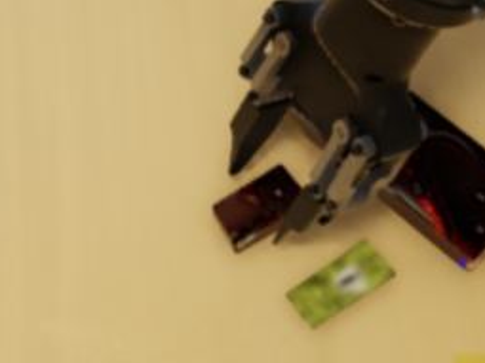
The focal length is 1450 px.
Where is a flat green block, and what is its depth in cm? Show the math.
Pixel: (305, 297)
Endpoints: (298, 311), (380, 256)
Apparent size = sqrt((380 - 298)**2 + (311 - 256)**2) = 99 px
Real size ~ 5.1 cm
Depth = focal length * real size / apparent size = 1450 * 5.1 / 99 = 74.7 cm
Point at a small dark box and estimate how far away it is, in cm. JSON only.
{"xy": [271, 191], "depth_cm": 75.3}
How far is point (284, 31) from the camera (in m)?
0.671
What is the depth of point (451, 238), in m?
0.726
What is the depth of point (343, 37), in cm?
61.8
